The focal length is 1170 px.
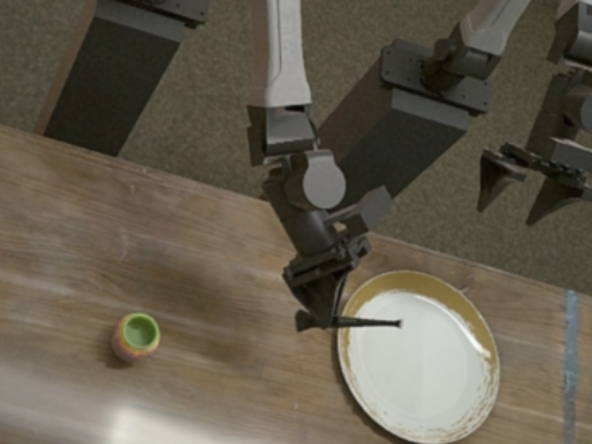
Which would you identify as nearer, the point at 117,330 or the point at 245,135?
the point at 117,330

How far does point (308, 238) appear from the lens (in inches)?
56.74

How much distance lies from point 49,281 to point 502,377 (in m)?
0.694

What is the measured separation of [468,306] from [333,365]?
0.816ft

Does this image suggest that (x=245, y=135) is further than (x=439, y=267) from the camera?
Yes

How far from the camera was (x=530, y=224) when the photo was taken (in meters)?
1.607

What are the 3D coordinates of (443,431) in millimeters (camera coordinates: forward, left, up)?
(1684, -210, -299)

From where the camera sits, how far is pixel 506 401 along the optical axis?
1758mm

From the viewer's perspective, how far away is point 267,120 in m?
1.417

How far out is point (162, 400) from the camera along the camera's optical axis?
154.8 centimetres

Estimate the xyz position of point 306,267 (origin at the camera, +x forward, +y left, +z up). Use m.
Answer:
(1.448, -0.012, -0.056)

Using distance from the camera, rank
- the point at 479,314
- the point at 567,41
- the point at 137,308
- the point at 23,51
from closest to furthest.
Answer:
the point at 567,41, the point at 137,308, the point at 479,314, the point at 23,51

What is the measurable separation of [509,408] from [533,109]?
1607mm

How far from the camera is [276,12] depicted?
55.18 inches

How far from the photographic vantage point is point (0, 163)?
5.228ft

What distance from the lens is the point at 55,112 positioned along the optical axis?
200.8 cm

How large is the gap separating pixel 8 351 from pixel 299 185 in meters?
0.448
